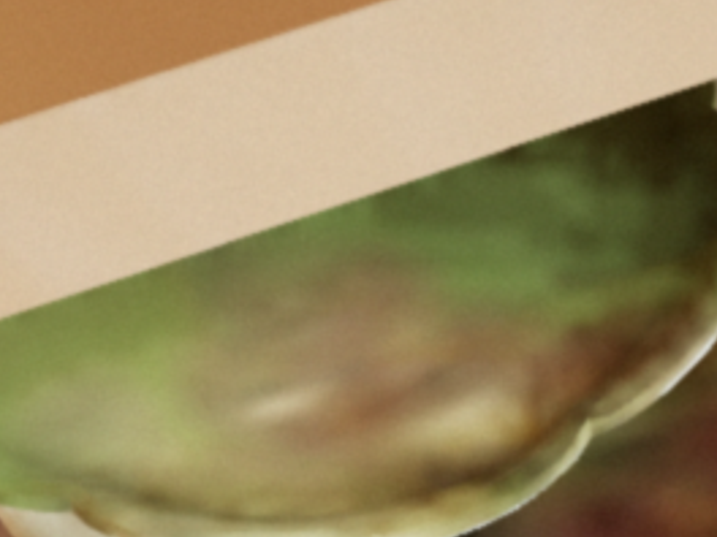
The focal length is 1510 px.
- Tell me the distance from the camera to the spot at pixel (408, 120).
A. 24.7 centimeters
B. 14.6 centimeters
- A. 24.7 centimeters
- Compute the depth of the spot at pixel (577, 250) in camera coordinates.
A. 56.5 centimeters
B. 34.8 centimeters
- B. 34.8 centimeters
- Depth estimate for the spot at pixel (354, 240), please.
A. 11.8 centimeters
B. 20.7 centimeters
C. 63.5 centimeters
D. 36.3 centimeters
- D. 36.3 centimeters
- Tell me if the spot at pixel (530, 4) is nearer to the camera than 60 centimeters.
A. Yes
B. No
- A. Yes
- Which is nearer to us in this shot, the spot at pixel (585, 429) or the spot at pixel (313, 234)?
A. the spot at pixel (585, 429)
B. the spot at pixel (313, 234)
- A. the spot at pixel (585, 429)
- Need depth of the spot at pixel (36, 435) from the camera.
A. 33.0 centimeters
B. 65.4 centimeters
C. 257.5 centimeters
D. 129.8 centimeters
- A. 33.0 centimeters
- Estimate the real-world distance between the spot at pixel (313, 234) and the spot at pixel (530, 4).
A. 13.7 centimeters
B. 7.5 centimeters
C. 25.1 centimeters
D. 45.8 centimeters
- A. 13.7 centimeters
